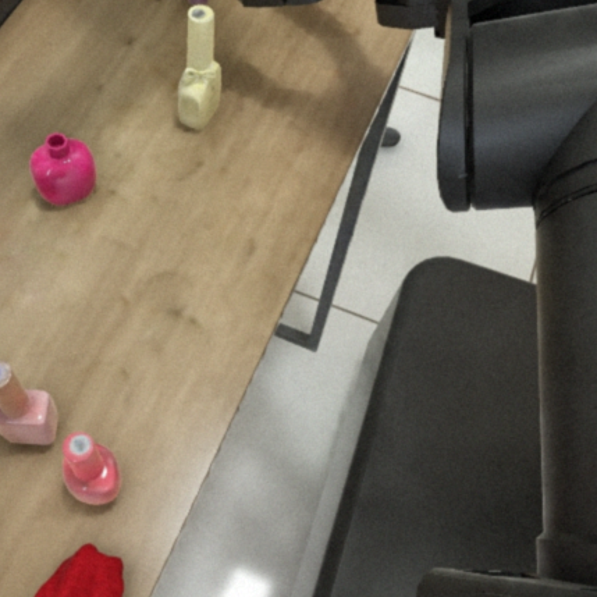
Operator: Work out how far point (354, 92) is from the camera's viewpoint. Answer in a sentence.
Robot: As far as I can tell, point (354, 92) is 20.6 in from the camera.
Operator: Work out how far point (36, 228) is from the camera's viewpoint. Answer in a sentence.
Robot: As far as I can tell, point (36, 228) is 16.7 in from the camera.
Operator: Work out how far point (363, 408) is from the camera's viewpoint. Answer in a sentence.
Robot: As far as I can tell, point (363, 408) is 34.6 in from the camera.
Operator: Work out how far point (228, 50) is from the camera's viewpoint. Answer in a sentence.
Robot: As far as I can tell, point (228, 50) is 20.7 in from the camera.
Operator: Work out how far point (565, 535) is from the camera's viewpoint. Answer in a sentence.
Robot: As far as I can tell, point (565, 535) is 8.8 in from the camera.
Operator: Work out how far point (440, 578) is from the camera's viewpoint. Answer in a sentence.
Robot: As far as I can tell, point (440, 578) is 8.6 in from the camera.
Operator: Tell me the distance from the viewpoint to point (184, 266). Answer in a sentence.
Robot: The depth of point (184, 266) is 16.8 in.
